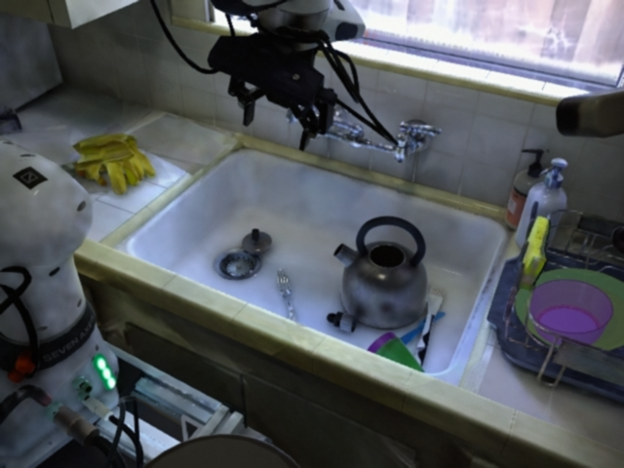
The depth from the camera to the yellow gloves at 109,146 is 1.35 m.
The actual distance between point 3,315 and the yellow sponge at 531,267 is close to 0.74 m.
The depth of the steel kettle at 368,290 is 1.16 m.
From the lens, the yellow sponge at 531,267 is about 0.88 m away.
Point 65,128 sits 1.50 m from the camera.
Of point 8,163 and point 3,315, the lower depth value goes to point 8,163.
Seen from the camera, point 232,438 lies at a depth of 0.10 m.
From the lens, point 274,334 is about 0.96 m away.
